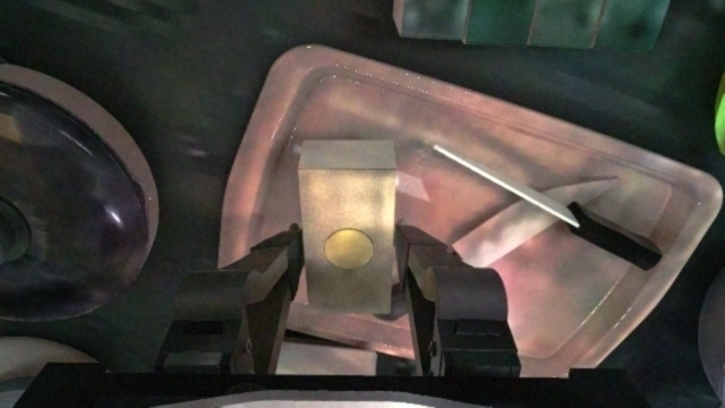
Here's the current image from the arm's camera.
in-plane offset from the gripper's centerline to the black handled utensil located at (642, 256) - right by 14 cm / down by 2 cm
